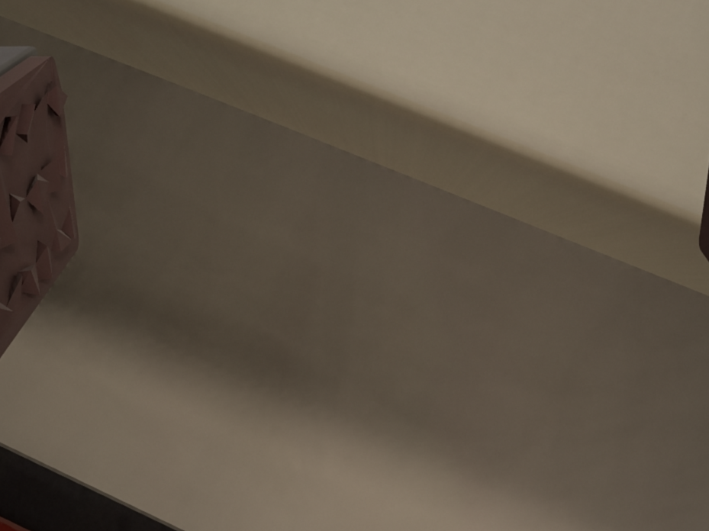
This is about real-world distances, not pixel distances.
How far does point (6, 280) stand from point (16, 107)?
1.5 cm

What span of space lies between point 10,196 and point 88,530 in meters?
0.74

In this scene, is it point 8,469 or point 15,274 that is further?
point 8,469

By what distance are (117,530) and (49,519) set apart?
0.174 feet

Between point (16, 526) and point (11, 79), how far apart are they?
614 millimetres

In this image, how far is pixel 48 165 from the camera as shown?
90 millimetres

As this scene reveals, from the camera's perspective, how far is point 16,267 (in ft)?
0.28

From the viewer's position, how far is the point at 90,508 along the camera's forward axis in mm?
771

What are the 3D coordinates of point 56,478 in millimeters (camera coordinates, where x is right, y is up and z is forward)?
(-228, -163, 772)

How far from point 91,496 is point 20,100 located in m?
0.73

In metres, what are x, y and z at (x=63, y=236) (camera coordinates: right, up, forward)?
(-0.027, 0.003, 0.094)

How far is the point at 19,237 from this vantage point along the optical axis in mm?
84

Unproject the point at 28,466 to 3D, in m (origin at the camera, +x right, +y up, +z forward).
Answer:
(-0.249, -0.154, 0.773)

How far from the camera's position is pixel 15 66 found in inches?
3.49

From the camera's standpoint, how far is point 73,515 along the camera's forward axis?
0.77 m

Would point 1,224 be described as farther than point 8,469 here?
No

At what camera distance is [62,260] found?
0.314ft

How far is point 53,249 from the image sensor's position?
0.301ft

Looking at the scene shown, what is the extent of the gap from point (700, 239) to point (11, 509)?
0.76m

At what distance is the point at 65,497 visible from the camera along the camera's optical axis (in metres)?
0.77
